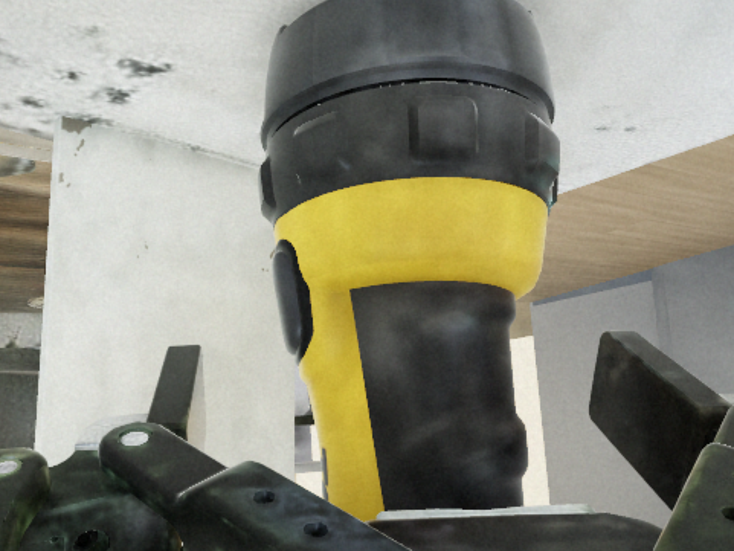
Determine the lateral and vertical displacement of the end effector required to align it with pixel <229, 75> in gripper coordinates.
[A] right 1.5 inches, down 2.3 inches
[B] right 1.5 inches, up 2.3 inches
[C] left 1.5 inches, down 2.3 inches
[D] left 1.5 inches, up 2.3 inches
[D]
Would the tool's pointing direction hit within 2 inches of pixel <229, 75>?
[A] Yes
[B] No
[B]
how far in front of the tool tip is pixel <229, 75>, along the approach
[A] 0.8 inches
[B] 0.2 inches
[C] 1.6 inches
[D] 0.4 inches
[C]
